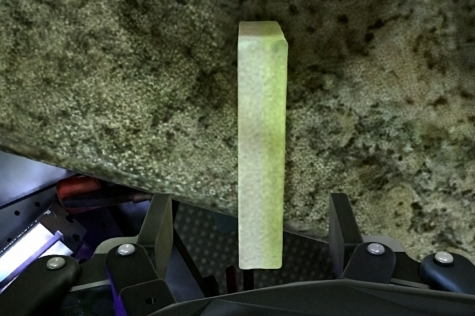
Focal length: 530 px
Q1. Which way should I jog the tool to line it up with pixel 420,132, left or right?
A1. right

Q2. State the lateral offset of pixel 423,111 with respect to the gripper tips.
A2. right: 10.0 centimeters

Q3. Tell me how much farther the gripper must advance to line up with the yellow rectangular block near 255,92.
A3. 4.2 centimeters

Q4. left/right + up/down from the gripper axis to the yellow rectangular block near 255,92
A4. right: 0.2 centimeters and up: 3.6 centimeters

